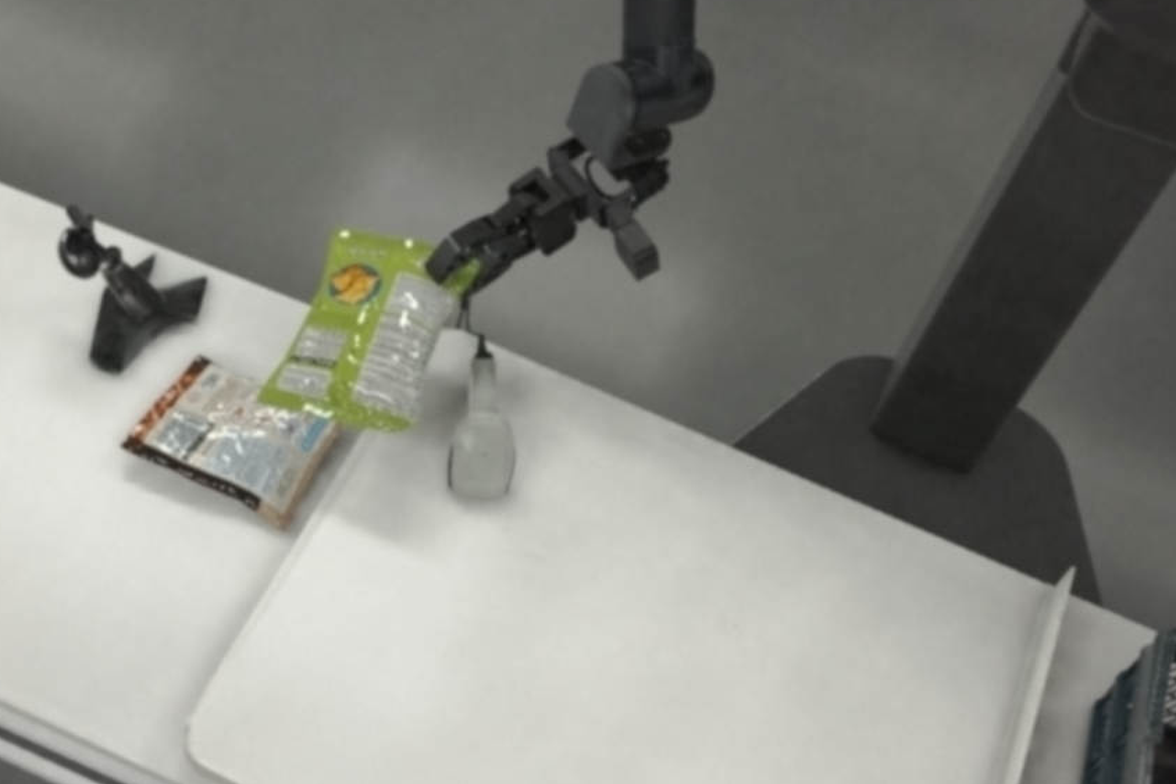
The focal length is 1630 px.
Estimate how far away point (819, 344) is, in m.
2.88
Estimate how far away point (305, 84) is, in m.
3.21
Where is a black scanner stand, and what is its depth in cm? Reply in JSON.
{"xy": [120, 316], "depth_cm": 188.3}
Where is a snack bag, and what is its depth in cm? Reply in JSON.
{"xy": [232, 456], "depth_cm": 175.9}
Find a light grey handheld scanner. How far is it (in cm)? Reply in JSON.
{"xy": [488, 458], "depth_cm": 170.8}
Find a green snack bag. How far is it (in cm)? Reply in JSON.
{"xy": [371, 307], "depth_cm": 171.7}
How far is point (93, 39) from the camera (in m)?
3.25
